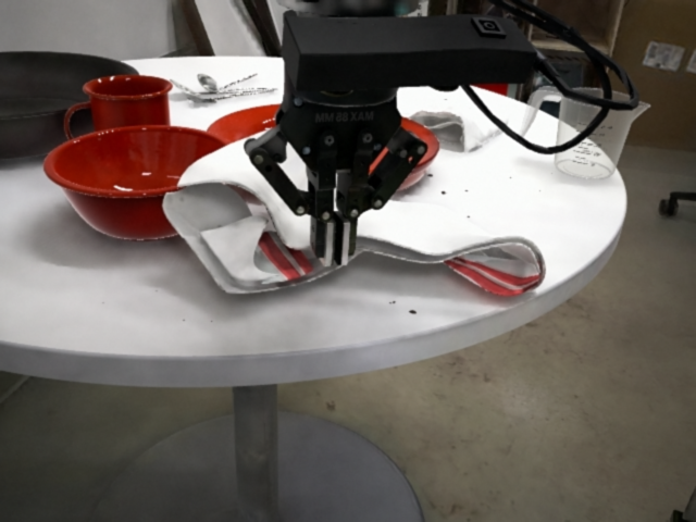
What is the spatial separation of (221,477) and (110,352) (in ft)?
2.953

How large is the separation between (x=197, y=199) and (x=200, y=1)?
1.600 meters

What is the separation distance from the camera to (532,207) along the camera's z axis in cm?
68.3

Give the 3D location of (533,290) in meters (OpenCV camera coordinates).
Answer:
(0.147, 0.024, 0.530)

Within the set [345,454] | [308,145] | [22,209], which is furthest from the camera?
[345,454]

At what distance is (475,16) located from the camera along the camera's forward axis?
0.362 meters

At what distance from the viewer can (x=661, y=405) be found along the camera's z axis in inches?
60.94

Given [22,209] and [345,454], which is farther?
[345,454]

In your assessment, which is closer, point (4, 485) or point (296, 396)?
point (4, 485)

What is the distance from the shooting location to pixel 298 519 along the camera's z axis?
3.903 feet

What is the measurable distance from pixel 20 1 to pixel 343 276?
114.7 cm

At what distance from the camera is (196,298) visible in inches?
19.86

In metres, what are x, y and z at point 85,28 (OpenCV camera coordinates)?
(-0.607, -0.537, 1.541)

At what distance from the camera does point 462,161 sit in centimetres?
79.3

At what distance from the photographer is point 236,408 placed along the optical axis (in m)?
1.025

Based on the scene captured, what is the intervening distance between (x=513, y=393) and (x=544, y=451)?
18.7 centimetres

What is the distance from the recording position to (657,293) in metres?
1.994
